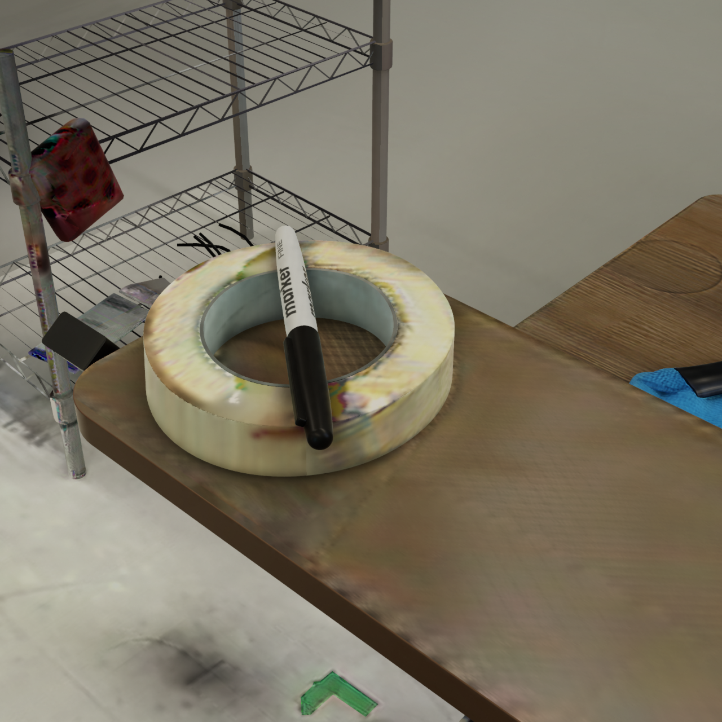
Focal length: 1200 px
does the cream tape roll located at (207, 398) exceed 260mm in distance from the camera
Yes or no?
Yes
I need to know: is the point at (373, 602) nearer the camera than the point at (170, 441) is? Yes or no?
Yes
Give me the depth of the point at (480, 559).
380mm
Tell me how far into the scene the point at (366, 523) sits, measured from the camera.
393mm
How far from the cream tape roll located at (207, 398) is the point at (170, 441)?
28mm
